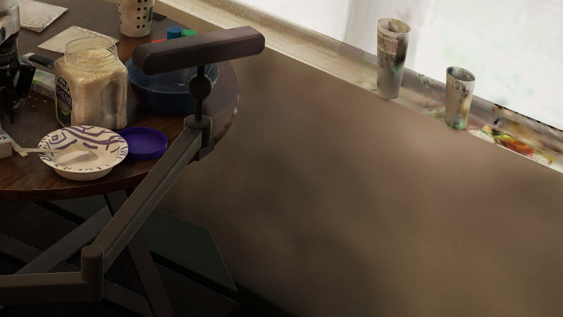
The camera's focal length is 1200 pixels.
**Question:** Is the large jar near 93,99 less than 1 m from the camera?
**Answer:** nope

**Question:** Is the utensil near 77,147 less than 3 m from the camera?
**Answer:** yep

**Question:** Is the spot at 390,132 less than 1.5 m from the camera?
**Answer:** nope

**Question:** Is the cup near 457,105 less than 5 m from the camera?
**Answer:** yep

**Question:** Is the spot at 169,313 less than 2 m from the camera?
**Answer:** nope

